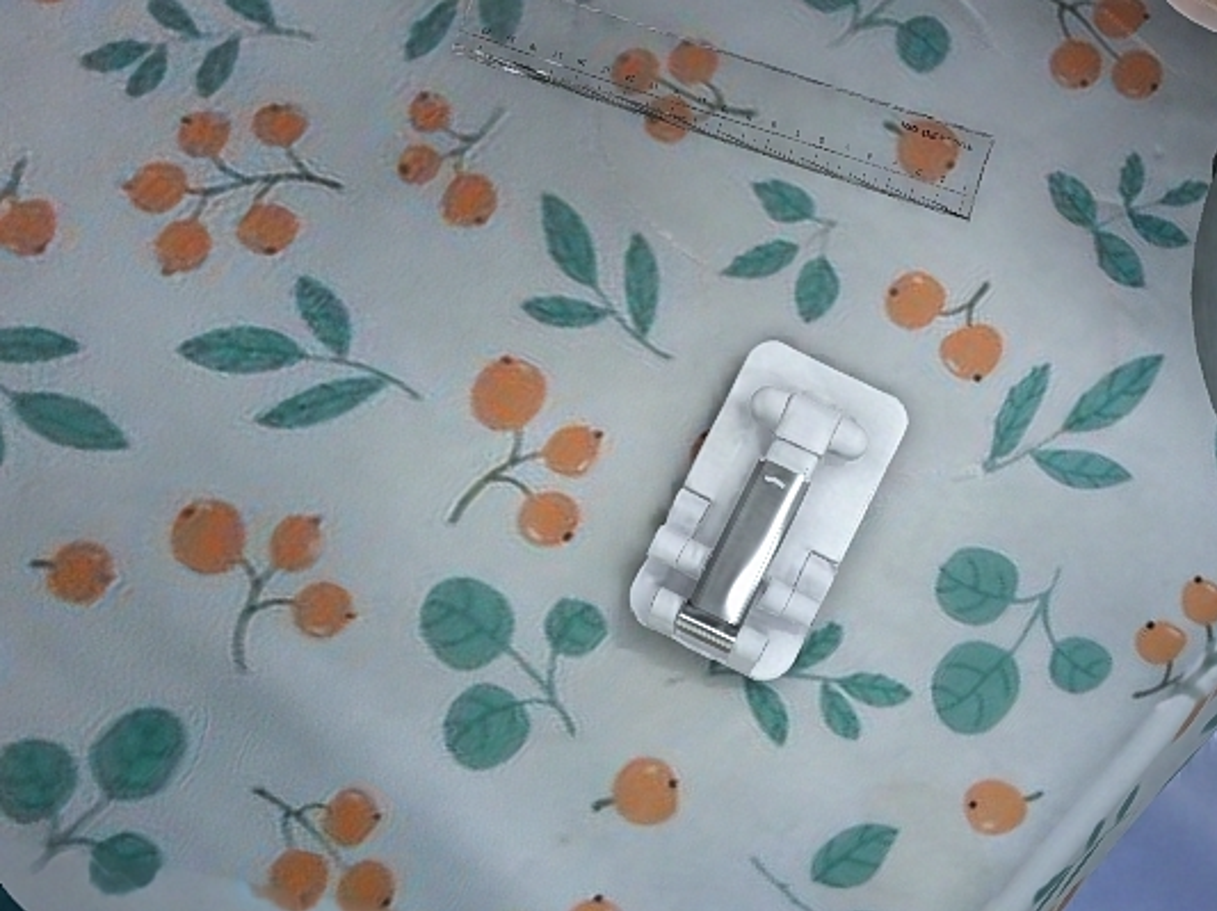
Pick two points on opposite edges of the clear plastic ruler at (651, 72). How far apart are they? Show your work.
True size ~ 21.2 cm
Endpoints: (466, 13), (981, 179)
Size in the image = sqrt((981 - 466)**2 + (179 - 13)**2) = 541 px
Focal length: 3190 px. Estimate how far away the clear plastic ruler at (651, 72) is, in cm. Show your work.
Distance = focal length * true size / size in the image = 3190 * 21.2 / 541 = 125.0 cm
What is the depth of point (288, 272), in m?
1.22
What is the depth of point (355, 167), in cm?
123.4
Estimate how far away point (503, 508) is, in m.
1.20
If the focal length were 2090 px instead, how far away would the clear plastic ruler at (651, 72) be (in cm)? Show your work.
Distance = focal length * true size / size in the image = 2090 * 21.2 / 541 = 81.9 cm
